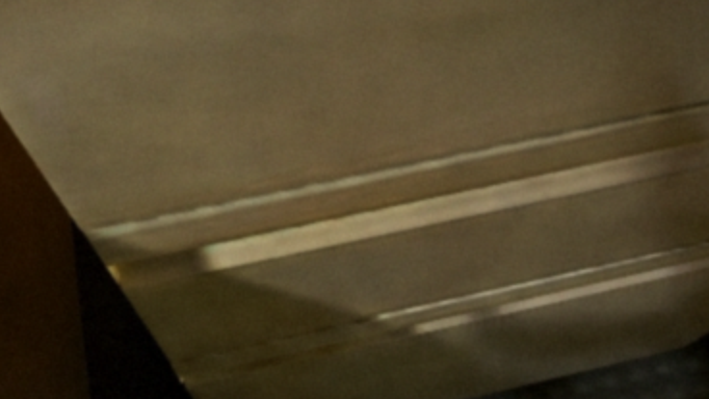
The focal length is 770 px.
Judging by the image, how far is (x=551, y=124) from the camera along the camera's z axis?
0.21m

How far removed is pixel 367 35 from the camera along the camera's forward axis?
0.15 m

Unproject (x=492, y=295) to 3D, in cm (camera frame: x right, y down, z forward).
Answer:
(6.3, 4.4, 35.7)

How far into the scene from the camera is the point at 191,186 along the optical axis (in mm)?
190

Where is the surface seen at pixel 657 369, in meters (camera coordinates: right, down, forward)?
(0.285, 0.161, 0.744)

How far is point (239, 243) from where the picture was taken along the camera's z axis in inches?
9.73

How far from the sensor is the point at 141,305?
257mm

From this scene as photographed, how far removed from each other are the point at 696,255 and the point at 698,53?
0.697 feet

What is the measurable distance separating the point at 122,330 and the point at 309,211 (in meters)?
0.56

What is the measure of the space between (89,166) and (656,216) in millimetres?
227

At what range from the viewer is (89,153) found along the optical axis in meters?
0.17

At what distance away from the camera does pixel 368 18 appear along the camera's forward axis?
0.15 m

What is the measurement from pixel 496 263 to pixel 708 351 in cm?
53.5

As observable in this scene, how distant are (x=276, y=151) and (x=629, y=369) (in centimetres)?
64.5

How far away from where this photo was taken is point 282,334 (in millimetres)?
331

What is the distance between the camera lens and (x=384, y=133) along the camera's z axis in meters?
0.19

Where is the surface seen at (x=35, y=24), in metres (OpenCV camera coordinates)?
(-0.053, -0.029, 0.126)

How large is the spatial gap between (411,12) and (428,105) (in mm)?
37
